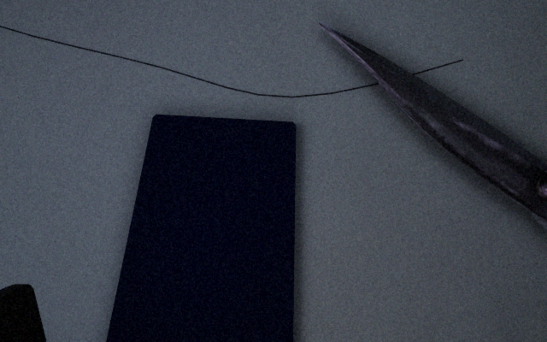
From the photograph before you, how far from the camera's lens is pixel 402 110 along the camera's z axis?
240mm

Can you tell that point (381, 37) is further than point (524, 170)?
Yes

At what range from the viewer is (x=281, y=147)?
0.768 ft

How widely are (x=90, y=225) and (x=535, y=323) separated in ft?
0.714

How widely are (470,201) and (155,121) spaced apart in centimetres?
16.0

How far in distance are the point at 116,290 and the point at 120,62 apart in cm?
11.4

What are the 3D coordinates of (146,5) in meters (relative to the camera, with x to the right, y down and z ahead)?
(-0.066, -0.086, 0.250)

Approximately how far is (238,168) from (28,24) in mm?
134

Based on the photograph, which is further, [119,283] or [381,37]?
[381,37]

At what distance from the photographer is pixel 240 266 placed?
226 millimetres

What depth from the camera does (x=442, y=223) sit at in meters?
0.232

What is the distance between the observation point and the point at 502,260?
0.229 m

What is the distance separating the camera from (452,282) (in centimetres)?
22.8

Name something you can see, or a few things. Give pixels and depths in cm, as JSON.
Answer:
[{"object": "dark scissors", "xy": [477, 151], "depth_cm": 22.6}]

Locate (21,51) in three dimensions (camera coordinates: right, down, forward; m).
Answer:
(-0.130, -0.062, 0.246)

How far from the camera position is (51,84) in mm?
244

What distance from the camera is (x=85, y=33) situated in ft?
0.812
